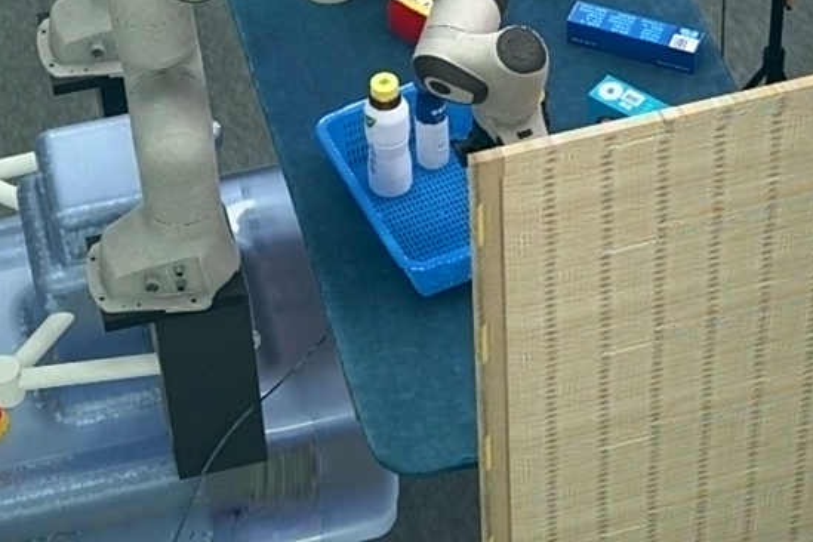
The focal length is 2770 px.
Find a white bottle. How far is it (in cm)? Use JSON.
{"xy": [387, 156], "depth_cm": 407.7}
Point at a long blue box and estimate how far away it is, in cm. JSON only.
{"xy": [610, 33], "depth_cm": 432.4}
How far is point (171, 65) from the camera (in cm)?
378.1
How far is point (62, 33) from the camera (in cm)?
430.5
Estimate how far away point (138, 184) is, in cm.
417.4
